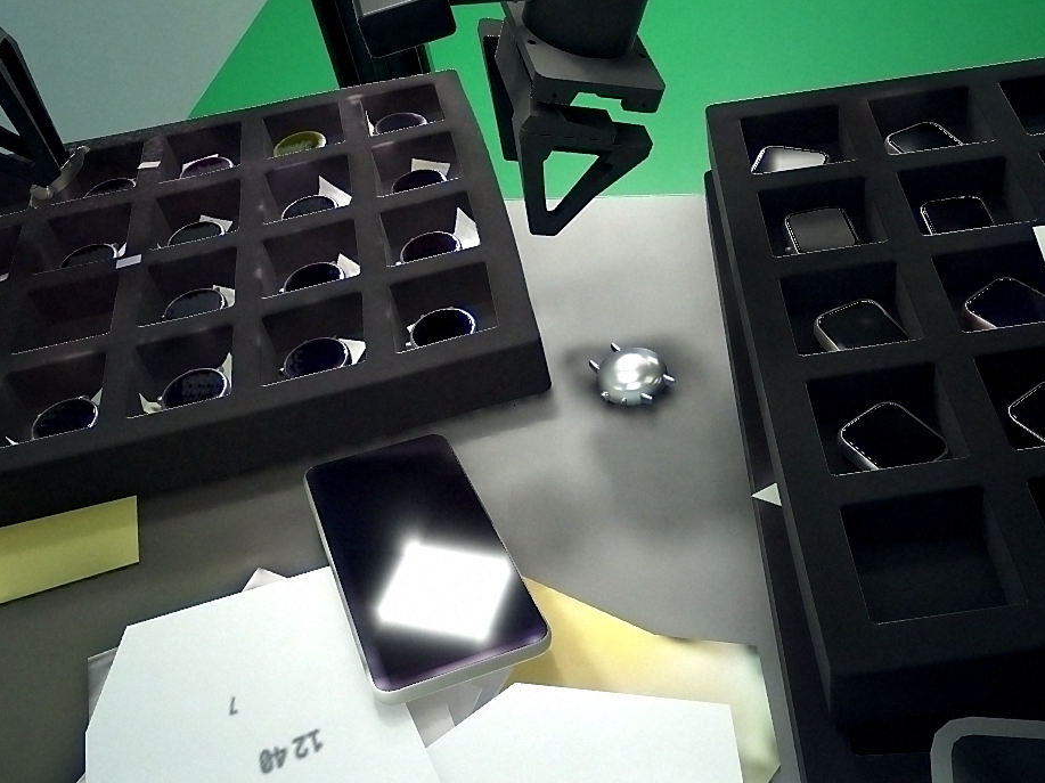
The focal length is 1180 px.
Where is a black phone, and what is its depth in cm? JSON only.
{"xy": [413, 537], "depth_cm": 58.1}
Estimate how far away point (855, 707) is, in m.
0.455
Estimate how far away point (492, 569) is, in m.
0.562
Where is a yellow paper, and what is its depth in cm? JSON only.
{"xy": [98, 538], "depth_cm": 64.2}
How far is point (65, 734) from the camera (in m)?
0.558
